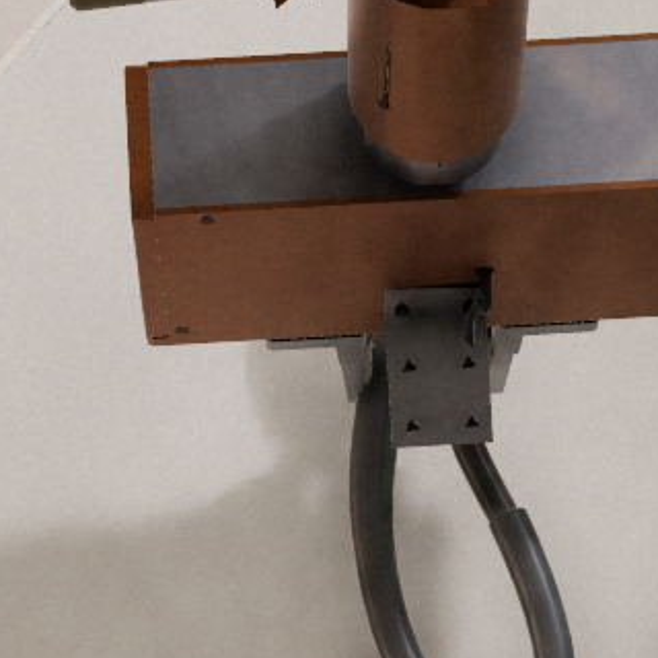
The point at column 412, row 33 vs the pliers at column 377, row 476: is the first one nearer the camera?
Yes.
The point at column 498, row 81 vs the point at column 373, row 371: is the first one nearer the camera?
Yes.
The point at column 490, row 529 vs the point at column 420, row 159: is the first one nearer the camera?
No.
